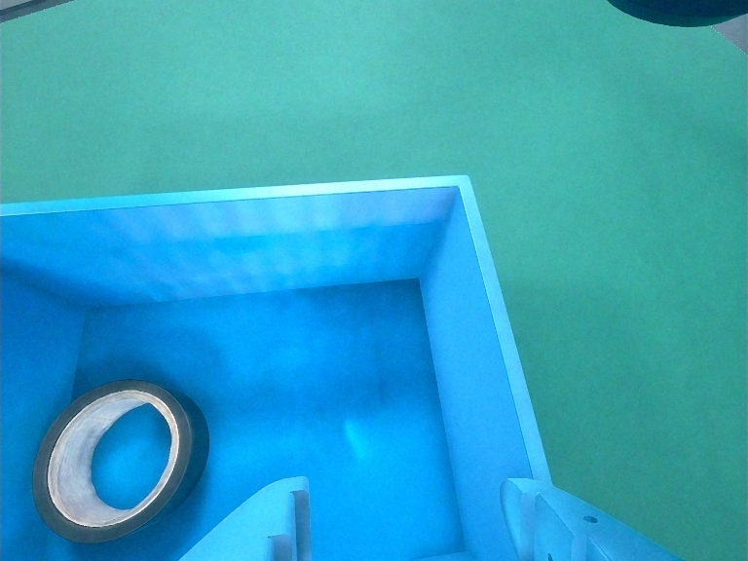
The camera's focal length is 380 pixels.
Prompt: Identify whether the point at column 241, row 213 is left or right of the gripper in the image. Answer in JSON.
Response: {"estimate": "left"}

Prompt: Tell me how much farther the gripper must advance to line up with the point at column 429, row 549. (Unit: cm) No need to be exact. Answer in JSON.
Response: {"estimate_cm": 8}

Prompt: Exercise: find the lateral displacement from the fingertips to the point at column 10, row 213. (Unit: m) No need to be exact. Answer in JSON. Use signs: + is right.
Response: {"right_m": -0.11}

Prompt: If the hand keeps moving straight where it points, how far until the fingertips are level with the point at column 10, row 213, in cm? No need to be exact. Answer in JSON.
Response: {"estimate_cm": 4}

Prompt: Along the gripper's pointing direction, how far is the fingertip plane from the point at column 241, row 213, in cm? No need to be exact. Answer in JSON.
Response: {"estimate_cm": 6}

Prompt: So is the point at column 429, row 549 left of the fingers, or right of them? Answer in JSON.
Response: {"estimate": "right"}

